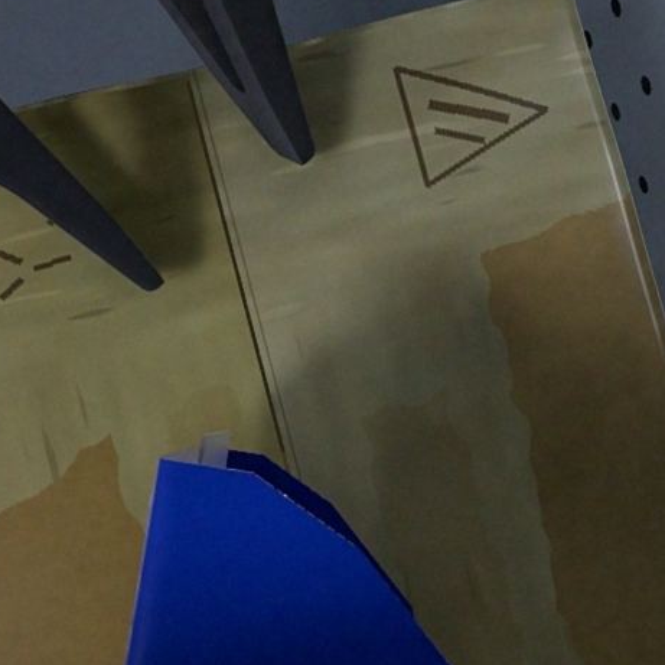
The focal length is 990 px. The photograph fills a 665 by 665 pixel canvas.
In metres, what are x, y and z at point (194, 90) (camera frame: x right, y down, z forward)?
(-0.025, -0.044, 0.181)

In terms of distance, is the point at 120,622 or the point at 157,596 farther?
the point at 120,622

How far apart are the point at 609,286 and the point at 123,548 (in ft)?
0.326

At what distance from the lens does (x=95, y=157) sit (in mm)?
179

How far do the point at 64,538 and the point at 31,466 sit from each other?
0.014 meters

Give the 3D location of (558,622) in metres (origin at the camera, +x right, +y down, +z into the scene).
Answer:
(0.040, 0.052, 0.177)

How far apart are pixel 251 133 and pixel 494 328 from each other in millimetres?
56

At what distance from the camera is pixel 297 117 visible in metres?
0.162

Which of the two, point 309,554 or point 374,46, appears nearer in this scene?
point 309,554

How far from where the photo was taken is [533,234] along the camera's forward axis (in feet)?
0.601

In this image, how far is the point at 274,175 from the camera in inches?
7.11

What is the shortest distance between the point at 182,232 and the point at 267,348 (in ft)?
0.085

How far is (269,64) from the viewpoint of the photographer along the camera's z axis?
153 millimetres

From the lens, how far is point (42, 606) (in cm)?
17.1

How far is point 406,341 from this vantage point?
180 millimetres

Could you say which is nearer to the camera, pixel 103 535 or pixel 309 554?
pixel 309 554

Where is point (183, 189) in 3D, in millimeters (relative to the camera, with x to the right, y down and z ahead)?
(-27, -26, 179)

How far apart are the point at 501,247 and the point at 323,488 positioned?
5.4 cm

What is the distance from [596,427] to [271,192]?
0.072 metres

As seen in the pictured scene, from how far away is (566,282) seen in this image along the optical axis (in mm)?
183

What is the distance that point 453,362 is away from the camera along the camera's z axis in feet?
0.590
